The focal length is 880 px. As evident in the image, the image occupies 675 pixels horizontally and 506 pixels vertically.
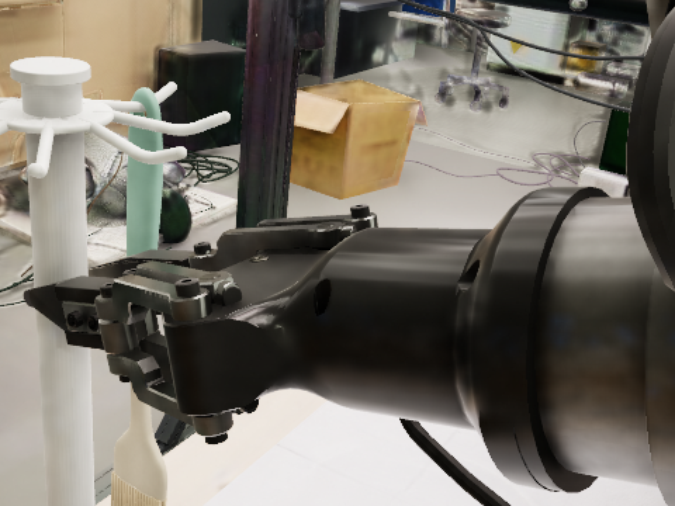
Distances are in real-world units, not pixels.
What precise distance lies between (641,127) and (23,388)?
6.734 feet

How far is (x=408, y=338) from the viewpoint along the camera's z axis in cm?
20.1

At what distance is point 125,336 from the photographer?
25.2 cm

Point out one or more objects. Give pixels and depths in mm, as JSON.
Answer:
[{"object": "white hook stand", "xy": [59, 201], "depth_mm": 292}]

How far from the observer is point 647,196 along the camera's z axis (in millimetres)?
99

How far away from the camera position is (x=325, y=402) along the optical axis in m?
0.914

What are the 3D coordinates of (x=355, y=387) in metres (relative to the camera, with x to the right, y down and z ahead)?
(0.004, 0.033, 0.216)

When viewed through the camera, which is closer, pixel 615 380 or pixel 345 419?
pixel 615 380

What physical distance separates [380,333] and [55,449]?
180mm

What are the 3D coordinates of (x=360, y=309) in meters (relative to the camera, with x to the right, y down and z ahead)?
(0.005, 0.013, 0.210)

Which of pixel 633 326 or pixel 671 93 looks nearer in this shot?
pixel 671 93

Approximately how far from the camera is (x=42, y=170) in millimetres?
241

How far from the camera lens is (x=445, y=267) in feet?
0.662

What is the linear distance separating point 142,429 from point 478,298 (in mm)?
232

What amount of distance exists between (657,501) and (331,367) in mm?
700

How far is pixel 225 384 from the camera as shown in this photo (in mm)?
217

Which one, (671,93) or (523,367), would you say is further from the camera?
(523,367)

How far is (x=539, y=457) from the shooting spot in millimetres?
181
